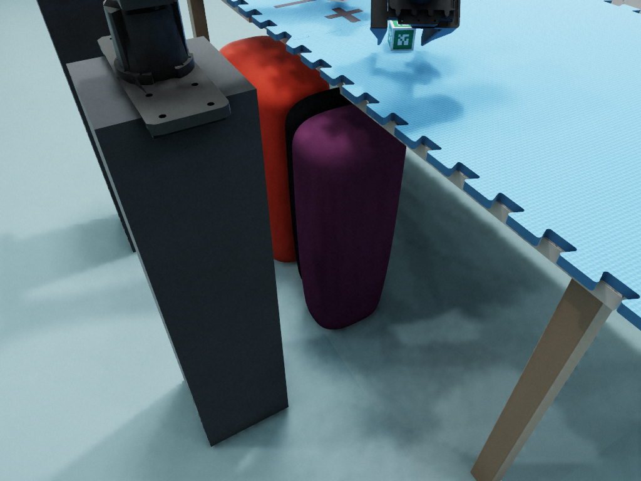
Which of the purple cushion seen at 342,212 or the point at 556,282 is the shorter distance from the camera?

When the purple cushion seen at 342,212 and the point at 556,282 are compared by distance to the camera, the closer is the purple cushion seen at 342,212.

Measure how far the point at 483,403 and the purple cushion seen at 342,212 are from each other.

The estimated distance from the purple cushion seen at 342,212 to the point at 483,403 is 42.5 centimeters.

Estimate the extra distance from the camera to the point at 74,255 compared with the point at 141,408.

Seen from the camera, the point at 74,255 lies further off than the point at 141,408 by about 25.8 centimeters.

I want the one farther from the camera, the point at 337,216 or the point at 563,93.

Between the point at 337,216 and the point at 563,93, the more distant from the lens is the point at 337,216.

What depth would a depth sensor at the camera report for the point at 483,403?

The point at 483,403 is at a depth of 84.5 centimeters.

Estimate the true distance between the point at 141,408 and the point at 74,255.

Going straight from the point at 141,408 to the point at 74,255 covers 43.8 centimeters.

